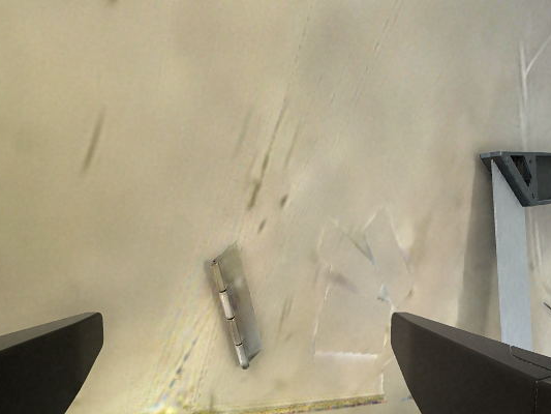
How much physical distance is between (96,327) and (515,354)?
0.333 feet

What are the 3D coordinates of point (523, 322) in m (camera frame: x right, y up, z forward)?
(0.178, -0.083, 0.264)

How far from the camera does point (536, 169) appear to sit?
0.873 ft

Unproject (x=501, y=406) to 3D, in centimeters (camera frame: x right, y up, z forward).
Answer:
(3.9, -3.5, 6.4)

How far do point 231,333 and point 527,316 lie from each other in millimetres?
232

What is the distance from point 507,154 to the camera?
0.803 ft

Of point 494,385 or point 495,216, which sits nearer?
point 494,385

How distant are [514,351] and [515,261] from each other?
8.91 inches

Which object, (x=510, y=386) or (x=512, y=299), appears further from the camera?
(x=512, y=299)

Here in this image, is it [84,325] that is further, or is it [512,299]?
[512,299]

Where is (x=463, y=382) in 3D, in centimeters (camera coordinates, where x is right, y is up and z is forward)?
(3.8, -3.5, 7.4)

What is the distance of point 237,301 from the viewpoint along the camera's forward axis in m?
0.159

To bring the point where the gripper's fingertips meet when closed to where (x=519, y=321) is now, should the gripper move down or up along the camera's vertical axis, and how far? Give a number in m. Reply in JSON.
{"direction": "down", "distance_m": 0.044}

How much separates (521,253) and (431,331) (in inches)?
9.01

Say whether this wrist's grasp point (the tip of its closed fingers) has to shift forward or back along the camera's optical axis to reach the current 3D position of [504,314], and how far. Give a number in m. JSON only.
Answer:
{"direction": "forward", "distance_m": 0.144}

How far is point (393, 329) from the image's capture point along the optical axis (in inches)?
4.16

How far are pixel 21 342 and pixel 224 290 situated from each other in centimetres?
8.6

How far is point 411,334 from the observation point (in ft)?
0.304

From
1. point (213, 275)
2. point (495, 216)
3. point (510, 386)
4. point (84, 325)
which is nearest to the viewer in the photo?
point (510, 386)

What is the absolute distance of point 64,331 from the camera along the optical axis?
0.282ft

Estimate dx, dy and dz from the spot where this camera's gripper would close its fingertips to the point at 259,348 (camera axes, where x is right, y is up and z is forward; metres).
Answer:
(0.001, -0.029, 0.061)

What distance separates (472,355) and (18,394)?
9.1cm

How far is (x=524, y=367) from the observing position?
6.2 centimetres

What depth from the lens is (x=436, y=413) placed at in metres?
0.083

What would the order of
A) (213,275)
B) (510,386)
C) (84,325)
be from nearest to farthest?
(510,386) < (84,325) < (213,275)

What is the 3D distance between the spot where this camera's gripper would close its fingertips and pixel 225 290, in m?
0.048

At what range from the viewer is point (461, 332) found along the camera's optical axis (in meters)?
0.084
